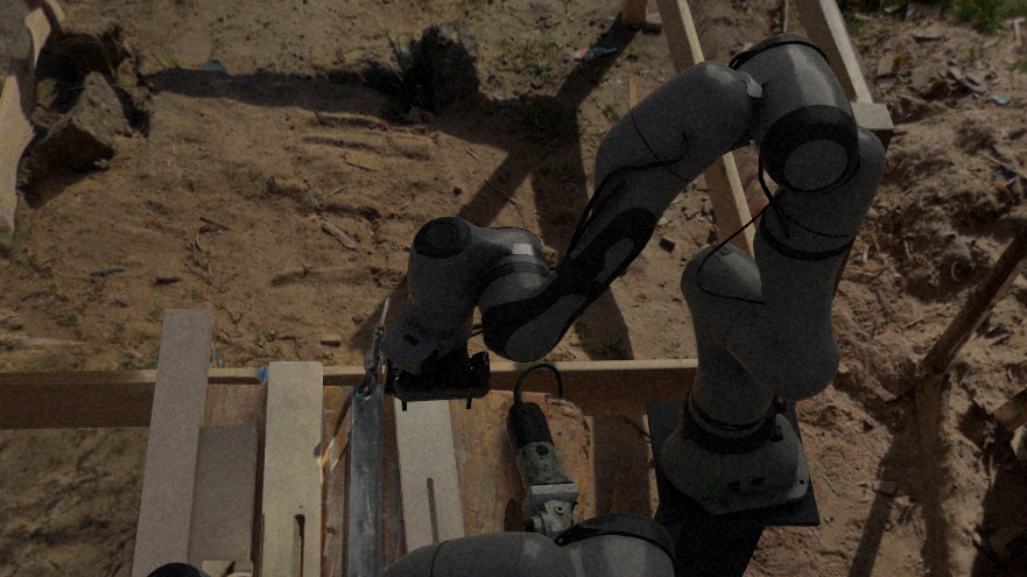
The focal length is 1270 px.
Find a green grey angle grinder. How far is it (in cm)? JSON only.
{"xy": [550, 488], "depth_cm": 184.9}
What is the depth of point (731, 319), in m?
1.65
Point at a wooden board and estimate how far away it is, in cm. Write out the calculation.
Location: (219, 541)
Edge pixels: (193, 495), (254, 498)
Apparent span = sqrt((254 - 193)**2 + (498 - 495)**2) = 61 px
Real span ~ 8.9 cm
Distance = focal length * real span / apparent span = 1270 * 8.9 / 61 = 185.3 cm
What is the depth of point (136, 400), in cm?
255.8
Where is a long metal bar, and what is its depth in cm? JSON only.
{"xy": [364, 562], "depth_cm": 184.2}
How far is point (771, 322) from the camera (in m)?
1.60
